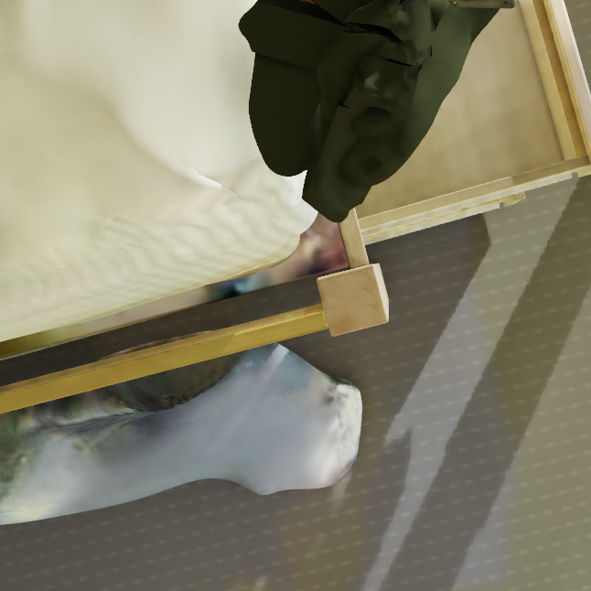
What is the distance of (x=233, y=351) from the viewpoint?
1.939m

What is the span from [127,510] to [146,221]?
1.244m

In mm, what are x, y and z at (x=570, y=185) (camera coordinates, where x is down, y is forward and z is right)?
(-175, 2925, 437)

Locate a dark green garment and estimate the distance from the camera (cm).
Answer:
(372,112), 156.1 cm

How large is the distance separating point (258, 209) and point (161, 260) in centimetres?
11.5

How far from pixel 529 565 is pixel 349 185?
1.465 m

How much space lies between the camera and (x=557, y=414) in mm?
2934

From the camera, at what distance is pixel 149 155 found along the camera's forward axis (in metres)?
1.752

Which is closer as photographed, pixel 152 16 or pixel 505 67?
pixel 152 16

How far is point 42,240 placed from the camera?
70.51 inches

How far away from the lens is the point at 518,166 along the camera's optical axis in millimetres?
2368

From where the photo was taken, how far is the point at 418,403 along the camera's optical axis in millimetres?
2944

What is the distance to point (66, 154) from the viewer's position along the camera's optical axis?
1.771 meters

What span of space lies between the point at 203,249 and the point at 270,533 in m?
1.186

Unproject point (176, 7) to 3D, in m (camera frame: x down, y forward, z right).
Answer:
(-0.277, 1.770, -0.115)

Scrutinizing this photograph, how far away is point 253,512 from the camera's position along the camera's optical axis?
9.710ft
